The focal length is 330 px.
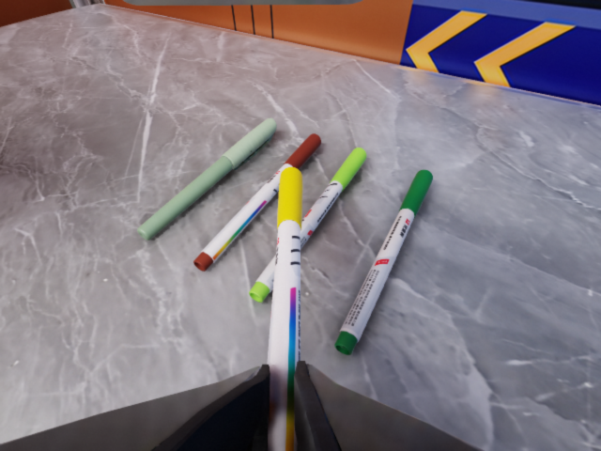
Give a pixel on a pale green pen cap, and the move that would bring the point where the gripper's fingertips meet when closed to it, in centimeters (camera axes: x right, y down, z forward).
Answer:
(238, 160), offset (-4.2, -9.6, 15.4)

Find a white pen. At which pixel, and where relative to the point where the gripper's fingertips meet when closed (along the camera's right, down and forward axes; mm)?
(374, 276), offset (44, -20, 82)

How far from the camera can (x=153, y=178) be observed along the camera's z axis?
0.823 feet

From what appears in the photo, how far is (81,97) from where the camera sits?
13.52 inches

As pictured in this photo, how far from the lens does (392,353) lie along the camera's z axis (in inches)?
6.25

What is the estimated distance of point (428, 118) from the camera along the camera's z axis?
1.023ft

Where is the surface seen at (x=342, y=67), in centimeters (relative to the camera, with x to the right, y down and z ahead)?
(5.1, -19.3, 40.4)

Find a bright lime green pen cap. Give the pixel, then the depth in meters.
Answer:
[348, 165], 0.238 meters

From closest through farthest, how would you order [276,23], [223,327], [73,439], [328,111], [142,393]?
[73,439]
[142,393]
[223,327]
[328,111]
[276,23]

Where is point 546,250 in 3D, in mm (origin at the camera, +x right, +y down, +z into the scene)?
(149, 15, 201)

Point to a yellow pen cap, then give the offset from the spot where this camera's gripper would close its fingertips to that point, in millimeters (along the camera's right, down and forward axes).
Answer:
(291, 209), offset (1, -55, 54)

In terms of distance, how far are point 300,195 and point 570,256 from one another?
6.64 inches

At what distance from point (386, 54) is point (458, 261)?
1.142ft

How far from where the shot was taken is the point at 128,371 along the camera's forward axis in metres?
0.154

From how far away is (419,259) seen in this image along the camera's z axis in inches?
7.75

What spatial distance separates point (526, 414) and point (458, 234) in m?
0.102

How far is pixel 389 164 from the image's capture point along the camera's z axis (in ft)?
0.855

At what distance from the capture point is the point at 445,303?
17.7cm

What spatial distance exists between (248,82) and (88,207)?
0.219 m

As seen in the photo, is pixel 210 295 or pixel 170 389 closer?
pixel 170 389

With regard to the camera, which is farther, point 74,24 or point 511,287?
point 74,24
